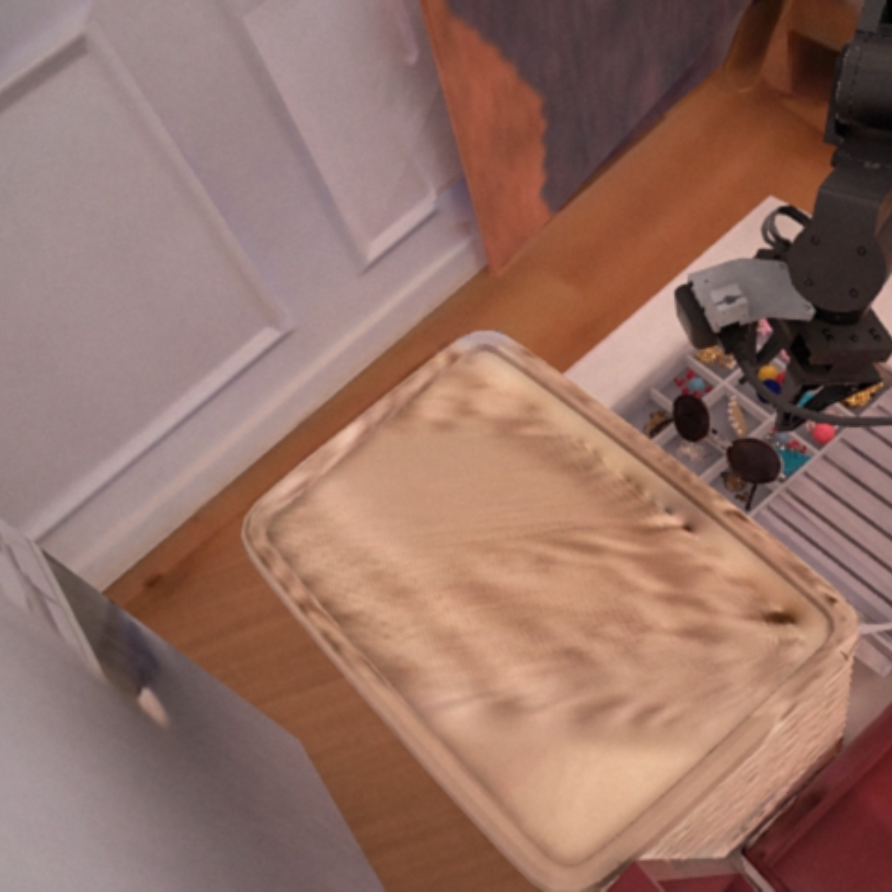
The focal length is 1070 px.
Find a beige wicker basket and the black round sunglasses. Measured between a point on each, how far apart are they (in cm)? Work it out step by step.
Beige wicker basket: pixel (705, 651), depth ~ 58.9 cm
Black round sunglasses: pixel (697, 424), depth ~ 90.7 cm
Offset across the image ~ 13.7 cm
Depth offset = 90.7 - 58.9 = 31.8 cm
Total distance = sqrt(offset across the image**2 + depth offset**2) = sqrt(13.7**2 + 31.8**2) = 34.6 cm
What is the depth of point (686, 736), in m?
0.567
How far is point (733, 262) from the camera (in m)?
0.716
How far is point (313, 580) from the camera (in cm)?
66.3
